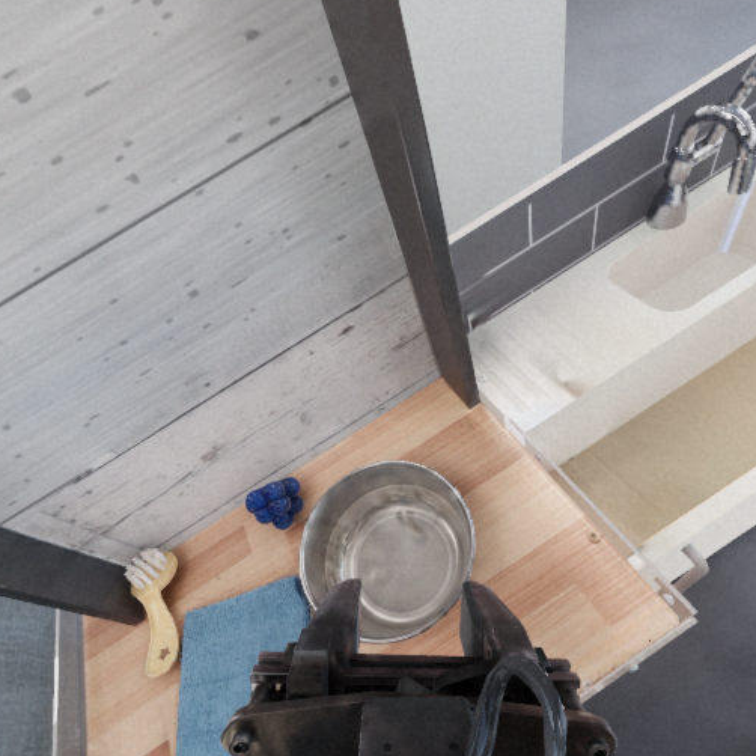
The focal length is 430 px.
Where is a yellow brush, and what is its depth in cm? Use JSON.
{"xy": [166, 562], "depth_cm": 36.2}
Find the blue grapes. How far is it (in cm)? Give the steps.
Pixel: (268, 499)
Edges: (266, 483), (289, 528)
Size in the image = √((289 - 266)² + (528 - 483)²) = 51 px
Actual size ≈ 4.2 cm
Distance from the camera = focal length · actual size / size in the image = 430 · 4.2 / 51 = 35.4 cm
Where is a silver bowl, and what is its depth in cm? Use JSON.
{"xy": [380, 544], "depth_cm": 32.9}
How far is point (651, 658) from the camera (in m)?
0.658
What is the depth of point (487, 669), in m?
0.118
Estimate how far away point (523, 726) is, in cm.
11.2
